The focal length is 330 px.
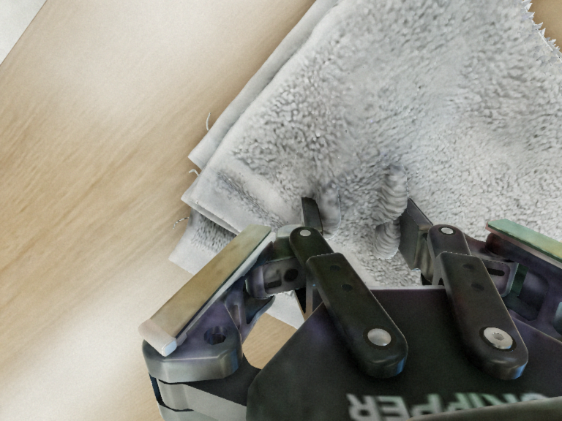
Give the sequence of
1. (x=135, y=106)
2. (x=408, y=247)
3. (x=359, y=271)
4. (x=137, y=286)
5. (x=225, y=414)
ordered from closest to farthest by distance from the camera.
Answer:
1. (x=225, y=414)
2. (x=408, y=247)
3. (x=135, y=106)
4. (x=359, y=271)
5. (x=137, y=286)

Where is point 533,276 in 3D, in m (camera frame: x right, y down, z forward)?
(0.087, 0.023, 0.112)

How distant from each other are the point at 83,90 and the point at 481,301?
0.607 ft

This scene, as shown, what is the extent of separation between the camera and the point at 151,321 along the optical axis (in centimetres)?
7.9

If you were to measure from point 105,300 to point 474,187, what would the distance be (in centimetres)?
23.2

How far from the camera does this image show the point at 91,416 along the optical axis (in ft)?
0.885

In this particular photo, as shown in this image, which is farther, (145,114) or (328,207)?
(145,114)

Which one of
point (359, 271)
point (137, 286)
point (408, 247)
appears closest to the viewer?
point (408, 247)

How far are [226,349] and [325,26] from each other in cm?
11.9

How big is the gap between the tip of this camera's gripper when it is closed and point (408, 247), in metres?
0.037

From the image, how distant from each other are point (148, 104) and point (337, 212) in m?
0.107

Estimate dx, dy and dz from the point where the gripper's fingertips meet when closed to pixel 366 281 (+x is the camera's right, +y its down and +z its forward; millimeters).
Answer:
(13, 41, 22)

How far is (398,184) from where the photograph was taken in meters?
0.142

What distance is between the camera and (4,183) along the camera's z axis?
18.1 centimetres

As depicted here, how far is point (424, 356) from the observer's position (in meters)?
0.074

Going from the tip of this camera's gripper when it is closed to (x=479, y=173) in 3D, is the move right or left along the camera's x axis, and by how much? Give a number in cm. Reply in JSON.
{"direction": "right", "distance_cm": 6.1}

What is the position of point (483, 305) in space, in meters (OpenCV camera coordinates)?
(0.050, 0.023, 0.080)

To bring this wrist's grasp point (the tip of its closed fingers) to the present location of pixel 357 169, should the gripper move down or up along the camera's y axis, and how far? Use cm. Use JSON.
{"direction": "up", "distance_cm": 1.8}

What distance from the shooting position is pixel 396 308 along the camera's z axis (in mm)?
88

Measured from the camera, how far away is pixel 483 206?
6.57 inches

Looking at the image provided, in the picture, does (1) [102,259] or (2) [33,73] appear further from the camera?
(1) [102,259]

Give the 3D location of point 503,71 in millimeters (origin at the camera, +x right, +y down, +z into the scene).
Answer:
(94, -58, 137)

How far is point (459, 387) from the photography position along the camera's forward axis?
0.067m

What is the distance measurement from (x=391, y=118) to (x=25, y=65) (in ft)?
0.563

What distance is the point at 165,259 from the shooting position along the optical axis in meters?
0.202

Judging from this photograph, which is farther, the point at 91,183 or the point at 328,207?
the point at 91,183

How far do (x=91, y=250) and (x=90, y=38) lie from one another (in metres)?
0.118
